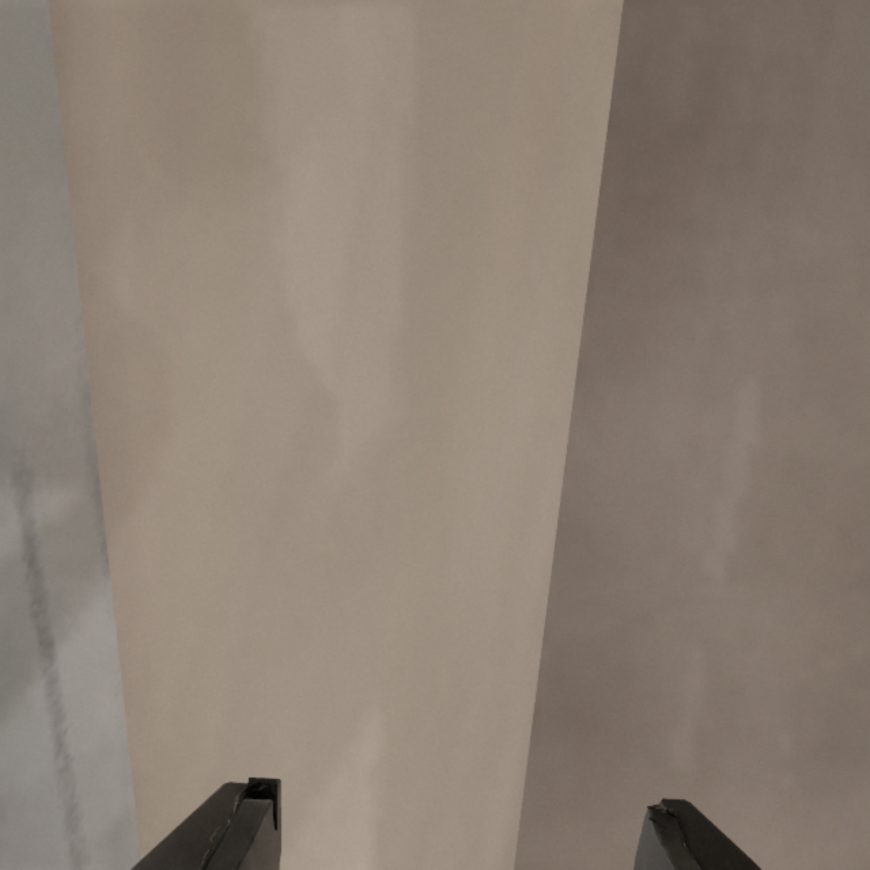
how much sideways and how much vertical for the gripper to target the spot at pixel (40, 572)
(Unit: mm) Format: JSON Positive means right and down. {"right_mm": -41, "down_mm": -22}
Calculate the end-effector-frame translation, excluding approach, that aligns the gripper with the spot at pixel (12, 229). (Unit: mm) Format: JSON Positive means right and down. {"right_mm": -38, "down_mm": -55}
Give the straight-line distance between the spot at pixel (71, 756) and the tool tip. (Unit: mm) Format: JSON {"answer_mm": 44}
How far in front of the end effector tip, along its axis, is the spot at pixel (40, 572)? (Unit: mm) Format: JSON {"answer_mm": 11}
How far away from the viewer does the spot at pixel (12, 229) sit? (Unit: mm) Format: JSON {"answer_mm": 85}
